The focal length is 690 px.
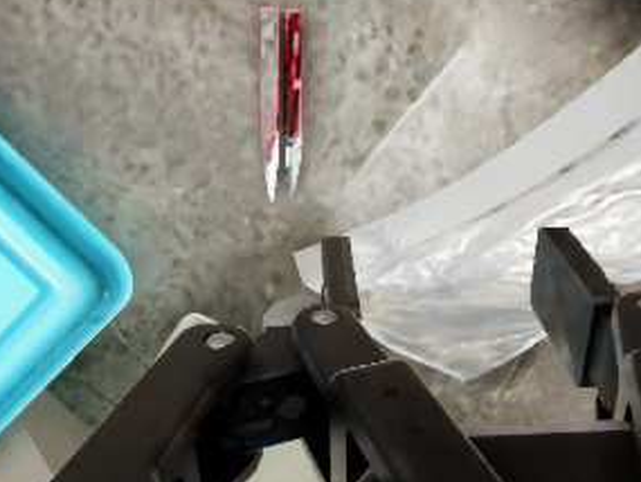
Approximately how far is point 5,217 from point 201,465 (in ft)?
0.961

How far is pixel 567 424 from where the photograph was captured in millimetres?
99

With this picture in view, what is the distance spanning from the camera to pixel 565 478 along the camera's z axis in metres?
0.088

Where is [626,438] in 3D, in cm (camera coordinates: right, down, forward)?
(4.3, 2.8, 9.5)

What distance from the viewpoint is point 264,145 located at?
0.380 meters

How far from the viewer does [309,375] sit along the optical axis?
0.118 meters

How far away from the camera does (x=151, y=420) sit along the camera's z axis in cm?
9.7

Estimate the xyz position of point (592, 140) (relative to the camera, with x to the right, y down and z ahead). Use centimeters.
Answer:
(10.1, -3.7, 25.5)

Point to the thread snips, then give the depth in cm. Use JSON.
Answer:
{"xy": [268, 129], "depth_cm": 37.1}

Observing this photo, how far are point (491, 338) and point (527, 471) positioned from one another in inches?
12.09

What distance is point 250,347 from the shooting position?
0.116 meters

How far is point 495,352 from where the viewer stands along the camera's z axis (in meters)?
0.410

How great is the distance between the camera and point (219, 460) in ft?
0.399
